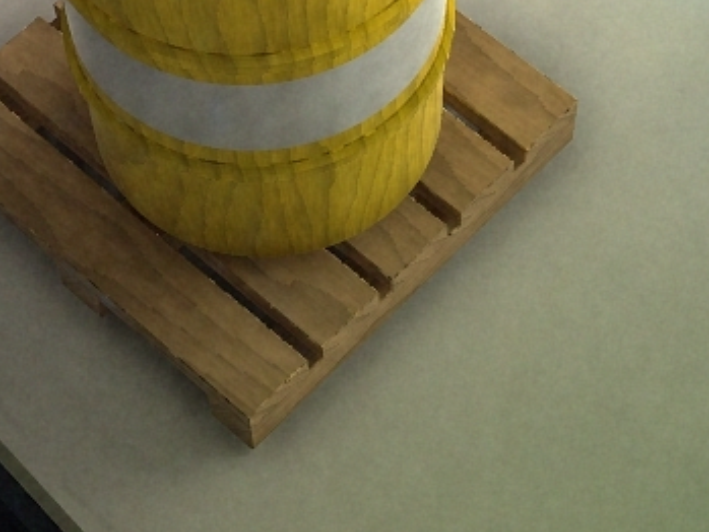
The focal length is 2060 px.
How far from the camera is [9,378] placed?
34.9cm

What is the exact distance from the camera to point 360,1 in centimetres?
28.7

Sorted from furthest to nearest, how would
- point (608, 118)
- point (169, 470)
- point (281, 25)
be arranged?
point (608, 118) > point (169, 470) > point (281, 25)

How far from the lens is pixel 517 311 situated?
35.3cm

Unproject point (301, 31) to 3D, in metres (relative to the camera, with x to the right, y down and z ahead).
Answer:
(-0.007, -0.033, 0.287)

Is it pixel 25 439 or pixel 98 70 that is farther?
pixel 25 439

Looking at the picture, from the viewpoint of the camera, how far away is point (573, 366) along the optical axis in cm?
34.8

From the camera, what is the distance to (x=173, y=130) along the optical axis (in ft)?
1.02

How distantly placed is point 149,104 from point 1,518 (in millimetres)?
502

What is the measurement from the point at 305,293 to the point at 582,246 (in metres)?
0.05

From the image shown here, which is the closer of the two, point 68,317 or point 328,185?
point 328,185

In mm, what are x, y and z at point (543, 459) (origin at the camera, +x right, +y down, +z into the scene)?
(31, 32, 340)

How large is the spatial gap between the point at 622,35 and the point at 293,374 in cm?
9.6

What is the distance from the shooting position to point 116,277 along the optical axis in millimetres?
342

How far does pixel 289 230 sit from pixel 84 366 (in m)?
0.04

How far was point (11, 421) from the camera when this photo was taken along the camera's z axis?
34.5cm

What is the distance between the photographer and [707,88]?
1.228 feet
